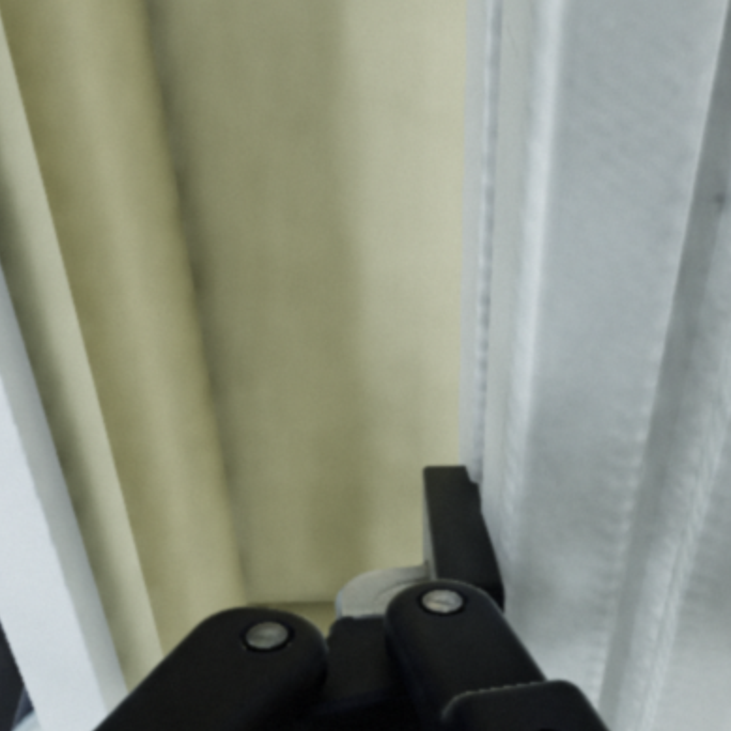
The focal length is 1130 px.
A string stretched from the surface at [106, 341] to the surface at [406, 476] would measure 7.0 in.
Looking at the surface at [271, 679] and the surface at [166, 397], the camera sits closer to the surface at [271, 679].
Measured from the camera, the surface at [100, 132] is 9.5 in away.
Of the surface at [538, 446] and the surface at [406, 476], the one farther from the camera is the surface at [406, 476].
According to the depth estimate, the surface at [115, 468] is 10.0 in from the camera.
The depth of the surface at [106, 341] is 9.7 in.
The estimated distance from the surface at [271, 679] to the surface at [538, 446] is 1.4 in.
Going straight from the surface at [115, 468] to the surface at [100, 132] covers 2.9 in.
